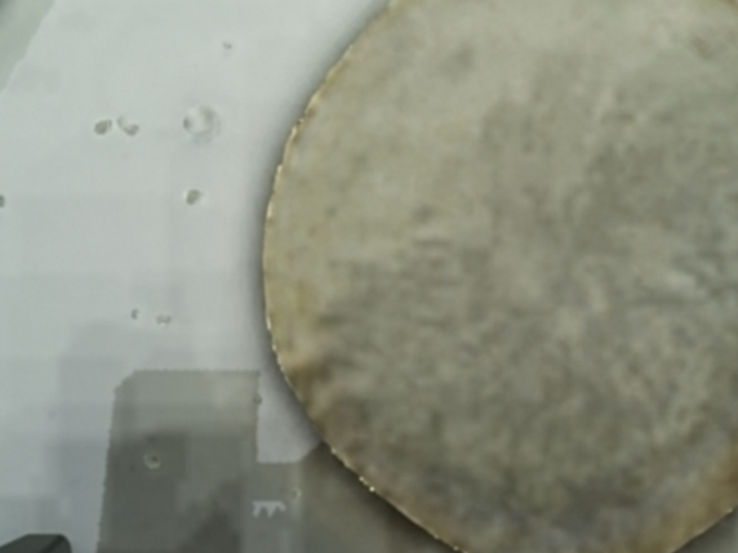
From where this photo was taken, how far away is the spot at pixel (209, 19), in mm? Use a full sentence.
Along the camera's viewing axis, the spot at pixel (209, 19) is 165 millimetres out.
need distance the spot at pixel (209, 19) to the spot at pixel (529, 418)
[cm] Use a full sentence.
Taking depth into account, the spot at pixel (209, 19) and the spot at pixel (529, 418) are 8 centimetres apart.
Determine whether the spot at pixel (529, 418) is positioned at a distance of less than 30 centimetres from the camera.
yes
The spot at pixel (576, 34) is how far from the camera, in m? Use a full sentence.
The camera is separated from the spot at pixel (576, 34) by 0.15 metres.
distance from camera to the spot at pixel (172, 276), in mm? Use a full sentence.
From the viewpoint of this photo, the spot at pixel (172, 276) is 163 millimetres away.
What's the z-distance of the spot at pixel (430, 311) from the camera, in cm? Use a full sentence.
Looking through the camera, the spot at pixel (430, 311) is about 15 centimetres away.
